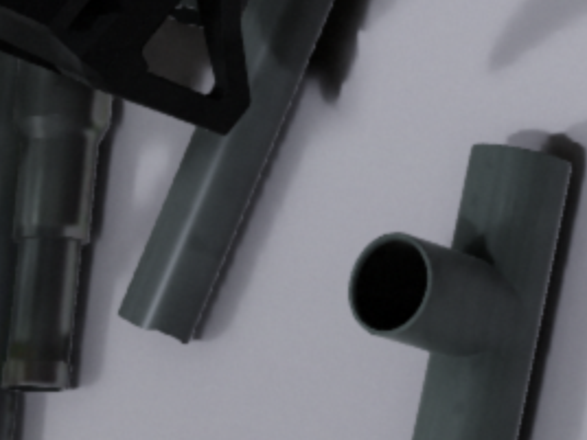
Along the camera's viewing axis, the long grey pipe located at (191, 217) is 37.1 inches out.
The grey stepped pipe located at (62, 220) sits 38.8 inches from the camera.
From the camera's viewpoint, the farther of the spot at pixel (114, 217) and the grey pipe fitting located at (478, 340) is the spot at pixel (114, 217).
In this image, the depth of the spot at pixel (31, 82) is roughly 39.2 inches.
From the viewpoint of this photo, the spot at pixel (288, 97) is 37.2 inches away.
